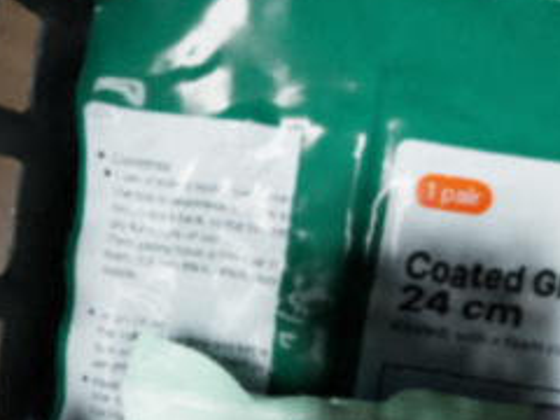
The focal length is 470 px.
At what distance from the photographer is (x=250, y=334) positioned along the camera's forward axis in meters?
0.106

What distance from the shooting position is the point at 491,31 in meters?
0.103

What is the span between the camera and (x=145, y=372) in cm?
9.0

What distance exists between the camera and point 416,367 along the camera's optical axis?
0.097 metres

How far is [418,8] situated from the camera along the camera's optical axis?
0.341 ft

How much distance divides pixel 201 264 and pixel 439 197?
0.175 feet

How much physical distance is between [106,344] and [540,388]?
0.095 metres

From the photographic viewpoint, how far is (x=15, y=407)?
0.113 metres

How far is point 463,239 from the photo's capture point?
94 mm

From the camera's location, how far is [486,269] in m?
0.094

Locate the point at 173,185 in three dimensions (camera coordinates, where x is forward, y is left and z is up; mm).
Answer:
(103, 23, 5)

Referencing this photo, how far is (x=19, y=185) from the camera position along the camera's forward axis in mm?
107

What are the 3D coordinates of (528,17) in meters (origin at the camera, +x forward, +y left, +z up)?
(0.103, -0.054, 0.041)

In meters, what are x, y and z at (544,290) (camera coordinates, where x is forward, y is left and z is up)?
(0.094, -0.055, -0.017)
